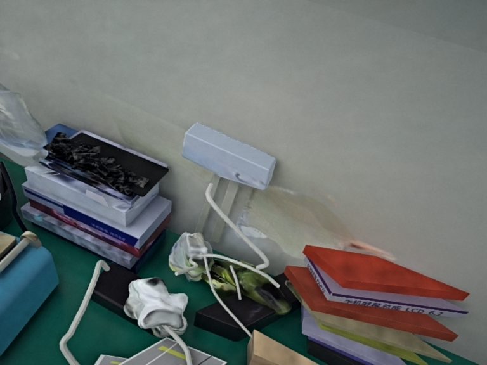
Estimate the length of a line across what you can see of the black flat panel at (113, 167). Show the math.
Actual span ≈ 15.9 cm
Edges: (51, 141), (155, 185)
Span in the image = √((155 − 51)² + (185 − 141)²) = 113 px
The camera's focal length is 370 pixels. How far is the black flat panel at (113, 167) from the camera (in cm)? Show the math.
Distance from the camera = focal length × actual span ÷ span in the image = 370 × 15.9 ÷ 113 = 52.1 cm
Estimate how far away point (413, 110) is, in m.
0.39
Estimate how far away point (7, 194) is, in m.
0.58
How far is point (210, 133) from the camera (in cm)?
48.9
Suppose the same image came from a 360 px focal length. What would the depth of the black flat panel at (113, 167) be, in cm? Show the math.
Distance from the camera = focal length × actual span ÷ span in the image = 360 × 15.9 ÷ 113 = 50.7 cm
